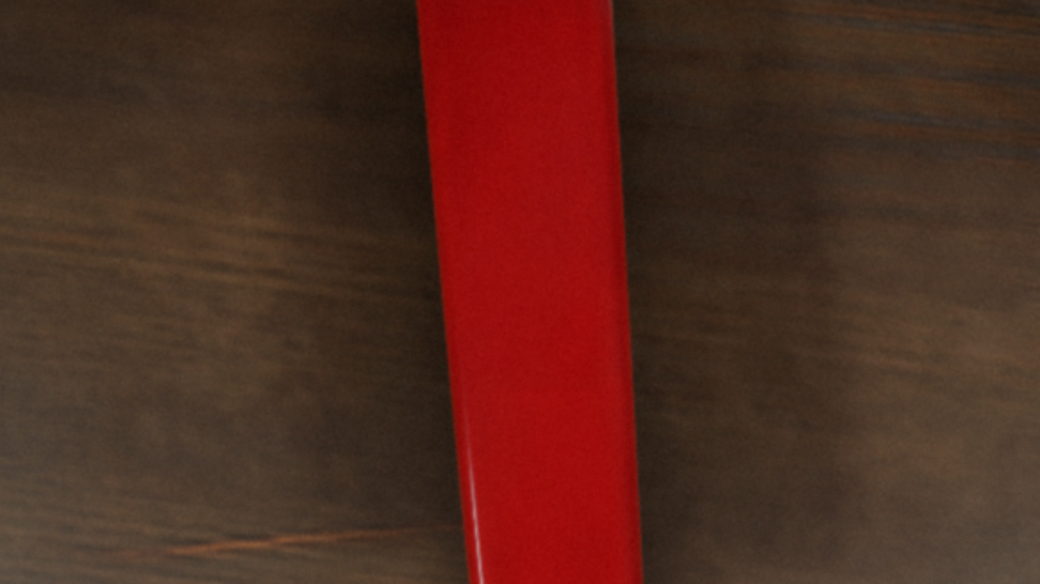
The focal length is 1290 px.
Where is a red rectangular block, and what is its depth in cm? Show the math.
Pixel: (503, 299)
Opposite edges: (448, 355), (630, 344)
Span in the image = √((630 - 448)² + (355 - 344)²) = 182 px
True span ≈ 2.1 cm
Distance = focal length · true span / span in the image = 1290 · 2.1 / 182 = 14.9 cm
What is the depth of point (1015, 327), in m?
0.19
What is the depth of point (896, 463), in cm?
18.9
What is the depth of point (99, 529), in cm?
18.8
